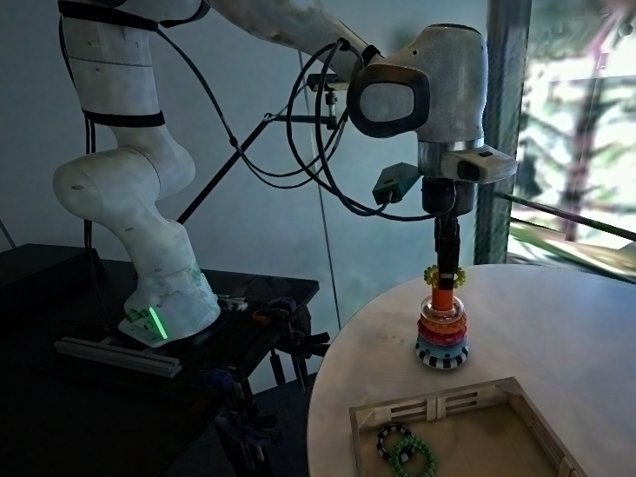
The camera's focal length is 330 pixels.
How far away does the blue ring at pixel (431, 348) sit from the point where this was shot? 23.9 inches
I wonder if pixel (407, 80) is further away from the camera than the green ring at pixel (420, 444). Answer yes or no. no
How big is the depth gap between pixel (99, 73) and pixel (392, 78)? 6.6 inches
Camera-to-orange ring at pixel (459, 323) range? 23.0 inches
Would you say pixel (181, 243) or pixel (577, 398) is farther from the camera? pixel (181, 243)
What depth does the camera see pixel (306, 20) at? 18.7 inches
